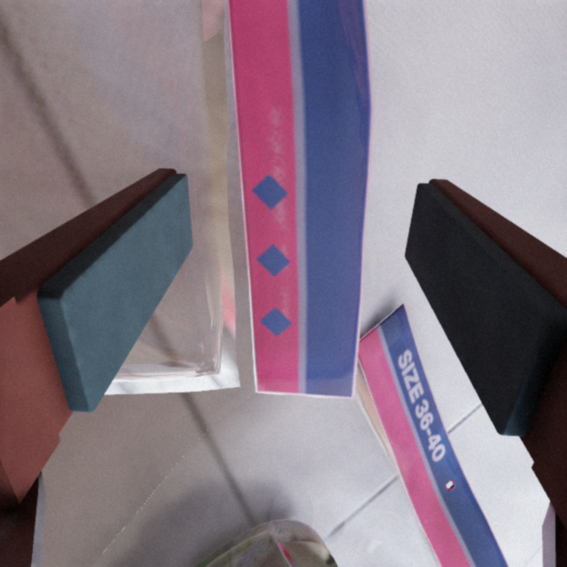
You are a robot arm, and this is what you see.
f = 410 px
The surface at (x=99, y=241) appears at a camera distance of 6.1 centimetres.
A string stretched from the surface at (x=107, y=330) to the surface at (x=407, y=228) would measure 20.5 centimetres.
Weighing the surface at (x=97, y=231) against the surface at (x=394, y=61) for camera distance, the nearer is the surface at (x=97, y=231).
